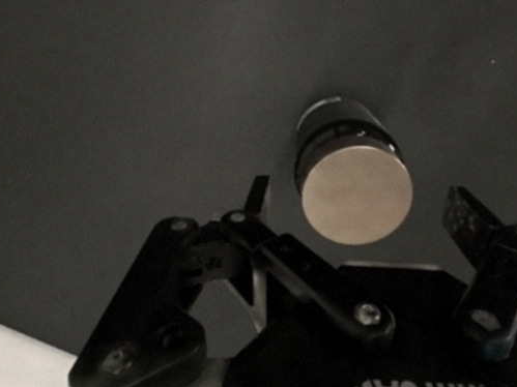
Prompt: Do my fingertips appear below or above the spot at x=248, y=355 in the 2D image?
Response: Above.

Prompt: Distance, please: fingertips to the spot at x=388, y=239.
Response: 6.1 inches.

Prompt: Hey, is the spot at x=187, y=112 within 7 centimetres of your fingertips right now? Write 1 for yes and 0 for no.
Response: 0

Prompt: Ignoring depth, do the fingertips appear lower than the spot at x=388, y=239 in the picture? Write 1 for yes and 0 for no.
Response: 0.

